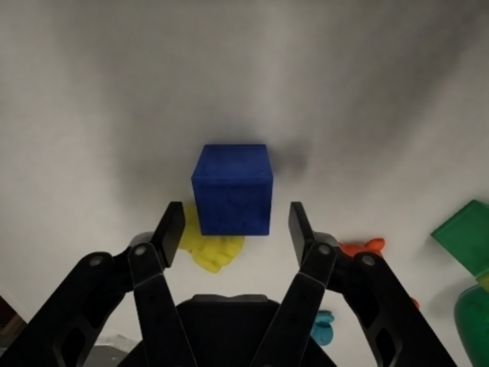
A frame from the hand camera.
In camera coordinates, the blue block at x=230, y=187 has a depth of 13.6cm.
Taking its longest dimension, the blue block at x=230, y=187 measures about 7.4cm.
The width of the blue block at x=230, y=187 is 5.2cm.
